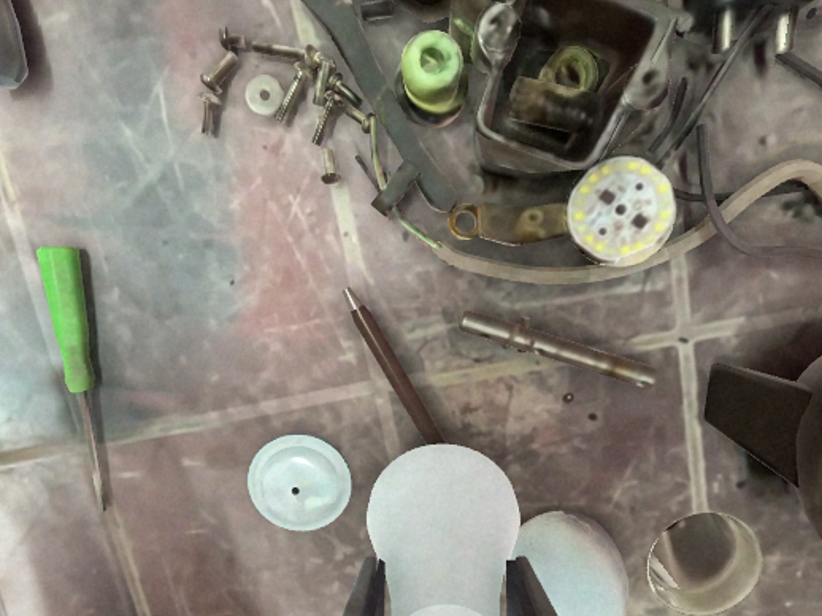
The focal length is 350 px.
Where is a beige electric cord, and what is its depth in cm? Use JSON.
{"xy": [549, 277], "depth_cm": 15.4}
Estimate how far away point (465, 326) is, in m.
0.15
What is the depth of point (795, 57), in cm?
14.7
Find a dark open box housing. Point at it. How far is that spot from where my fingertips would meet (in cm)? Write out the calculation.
Where the fingertips would meet: pixel (446, 593), depth ≈ 10.9 cm
Dark open box housing: pixel (597, 40), depth ≈ 11.8 cm
Forward = object depth − fingertip depth = 11.8 − 10.9 = 0.9 cm
Right of the fingertips ≈ 5.1 cm
Down from the fingertips ≈ -17.8 cm
Distance = √(forward² + right² + down²) = √(0.9² + 5.1² + (-17.8)²) = 18.5 cm
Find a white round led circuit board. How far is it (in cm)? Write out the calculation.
Position in the image: (600, 205)
Edge pixels: (579, 252), (661, 169)
Apparent span = √((661 − 579)² + (252 − 169)²) = 117 px
Actual span ≈ 4.4 cm
Distance = focal length × actual span / apparent span = 350 × 4.4 / 117 = 13.2 cm
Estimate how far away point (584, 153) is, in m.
0.12
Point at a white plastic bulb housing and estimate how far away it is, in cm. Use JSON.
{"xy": [443, 589], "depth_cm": 9.5}
